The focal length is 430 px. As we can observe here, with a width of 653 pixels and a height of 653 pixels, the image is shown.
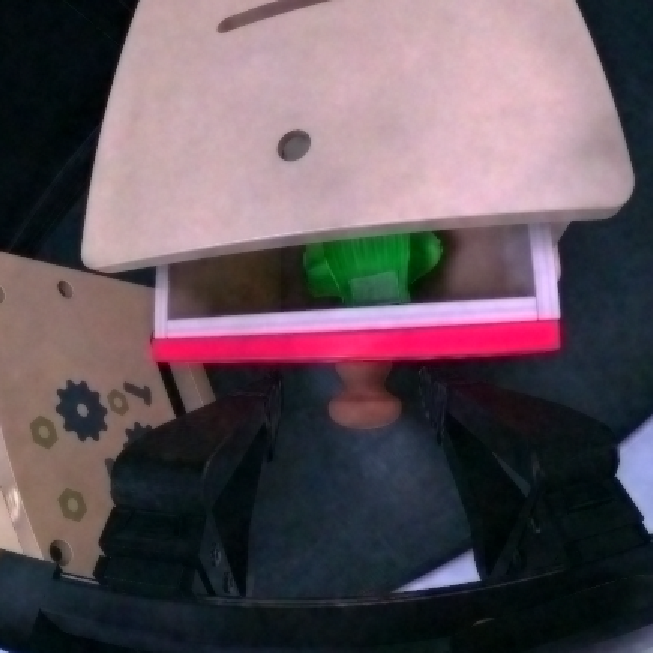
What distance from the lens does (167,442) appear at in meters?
0.084

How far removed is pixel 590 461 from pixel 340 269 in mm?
115

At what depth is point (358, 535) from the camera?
19.2 cm

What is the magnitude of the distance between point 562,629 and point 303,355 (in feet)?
0.274

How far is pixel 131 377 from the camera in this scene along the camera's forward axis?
171 millimetres

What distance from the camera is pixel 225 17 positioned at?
10.9 cm

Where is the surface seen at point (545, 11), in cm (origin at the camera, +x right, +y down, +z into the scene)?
(5.4, -7.9, 7.7)

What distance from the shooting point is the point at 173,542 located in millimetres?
65

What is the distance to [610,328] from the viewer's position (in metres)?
0.162

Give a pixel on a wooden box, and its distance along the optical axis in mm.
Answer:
(446, 75), 84 mm

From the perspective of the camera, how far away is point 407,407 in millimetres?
190

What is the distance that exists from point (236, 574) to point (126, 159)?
12.3cm

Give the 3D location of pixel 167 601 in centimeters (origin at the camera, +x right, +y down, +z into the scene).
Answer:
(-2.6, 4.4, 5.6)

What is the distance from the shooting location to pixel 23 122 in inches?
8.60

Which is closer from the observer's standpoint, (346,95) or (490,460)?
(346,95)

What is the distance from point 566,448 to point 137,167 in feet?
0.433

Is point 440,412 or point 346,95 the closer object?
point 346,95

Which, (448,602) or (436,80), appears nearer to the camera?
(448,602)
